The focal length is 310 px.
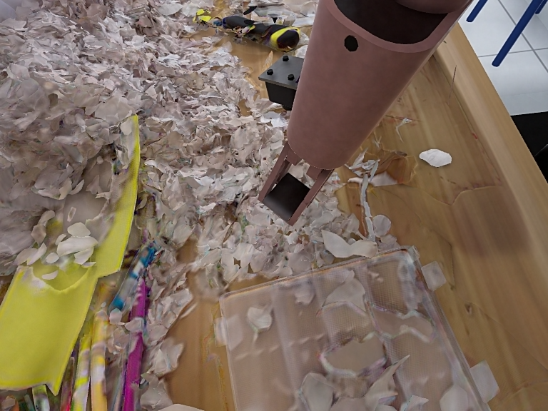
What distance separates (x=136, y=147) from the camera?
0.295 meters

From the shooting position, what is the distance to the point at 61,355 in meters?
0.263

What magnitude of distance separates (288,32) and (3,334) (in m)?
0.468

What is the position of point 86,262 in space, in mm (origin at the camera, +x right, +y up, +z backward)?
(-172, -53, -286)

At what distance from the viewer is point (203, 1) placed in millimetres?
501

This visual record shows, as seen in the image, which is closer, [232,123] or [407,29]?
[407,29]

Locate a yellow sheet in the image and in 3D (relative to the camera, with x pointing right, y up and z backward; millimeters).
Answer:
(53, 315), at (-195, -97, -275)

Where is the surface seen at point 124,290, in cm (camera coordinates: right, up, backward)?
(-14.3, -8.2, -29.8)

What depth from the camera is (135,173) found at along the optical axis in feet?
0.963

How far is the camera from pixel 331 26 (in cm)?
10.2

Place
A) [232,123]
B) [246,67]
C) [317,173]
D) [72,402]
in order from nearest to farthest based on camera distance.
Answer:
[317,173], [72,402], [232,123], [246,67]

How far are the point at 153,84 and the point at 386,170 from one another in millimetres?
287

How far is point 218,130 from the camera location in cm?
35.1

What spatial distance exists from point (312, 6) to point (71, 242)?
0.447 m

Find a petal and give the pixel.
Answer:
(335, 241)

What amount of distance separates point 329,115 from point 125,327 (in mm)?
275

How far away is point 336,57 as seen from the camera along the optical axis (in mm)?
108

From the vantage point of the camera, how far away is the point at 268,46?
446 mm

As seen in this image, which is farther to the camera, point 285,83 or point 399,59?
point 285,83

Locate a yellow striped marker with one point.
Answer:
(95, 350)
